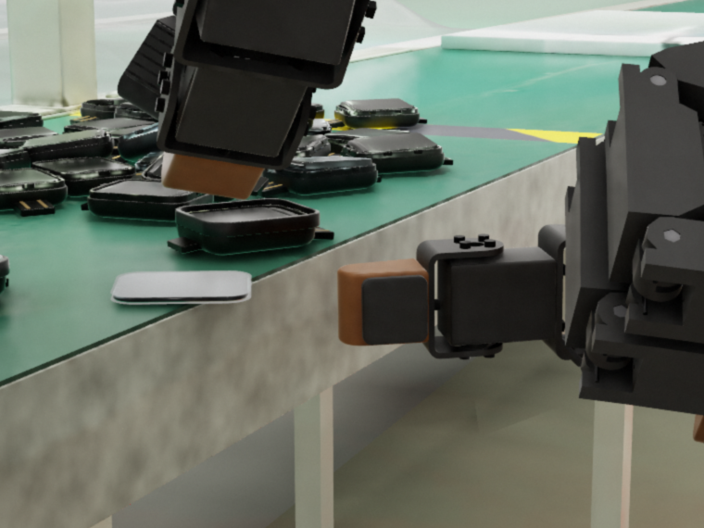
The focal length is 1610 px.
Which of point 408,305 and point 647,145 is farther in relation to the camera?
point 408,305

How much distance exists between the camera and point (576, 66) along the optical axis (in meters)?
1.22

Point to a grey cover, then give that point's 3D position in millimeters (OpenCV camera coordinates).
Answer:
(206,287), at (-44, 7, 482)

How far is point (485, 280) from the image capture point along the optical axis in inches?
20.59

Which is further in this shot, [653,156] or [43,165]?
[43,165]

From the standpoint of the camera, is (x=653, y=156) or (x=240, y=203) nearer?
(x=653, y=156)

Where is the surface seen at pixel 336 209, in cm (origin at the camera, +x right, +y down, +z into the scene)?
(-0.6, -2.1, 62.5)

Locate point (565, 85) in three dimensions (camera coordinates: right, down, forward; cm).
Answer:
(14.4, -12.0, 108.1)

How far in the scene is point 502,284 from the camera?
1.721 ft

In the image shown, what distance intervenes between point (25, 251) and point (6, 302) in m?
0.07

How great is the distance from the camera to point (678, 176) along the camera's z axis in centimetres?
37.5

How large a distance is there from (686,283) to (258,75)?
113 millimetres

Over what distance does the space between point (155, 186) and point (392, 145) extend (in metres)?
0.13

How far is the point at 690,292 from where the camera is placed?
36.7 centimetres

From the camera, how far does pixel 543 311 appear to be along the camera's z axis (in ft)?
1.74

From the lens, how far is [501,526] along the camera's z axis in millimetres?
2332

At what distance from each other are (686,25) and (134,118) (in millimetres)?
781

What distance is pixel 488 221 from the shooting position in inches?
27.26
